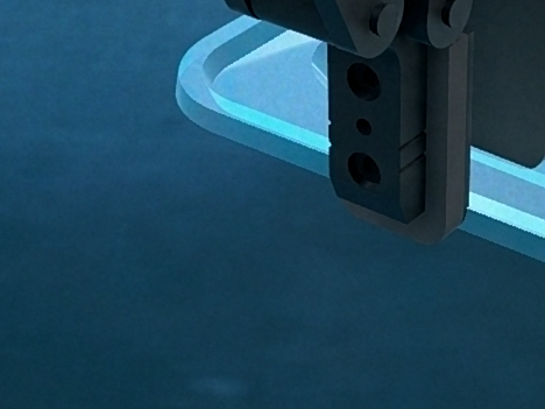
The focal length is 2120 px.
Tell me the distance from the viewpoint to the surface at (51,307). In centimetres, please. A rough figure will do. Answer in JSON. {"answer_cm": 42}
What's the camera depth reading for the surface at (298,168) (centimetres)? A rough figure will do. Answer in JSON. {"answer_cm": 46}
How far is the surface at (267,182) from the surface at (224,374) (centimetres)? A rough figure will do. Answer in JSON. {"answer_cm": 7}
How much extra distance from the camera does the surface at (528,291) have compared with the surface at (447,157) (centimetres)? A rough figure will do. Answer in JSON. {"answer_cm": 9}
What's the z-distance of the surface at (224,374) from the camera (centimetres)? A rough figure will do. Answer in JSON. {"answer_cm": 40}
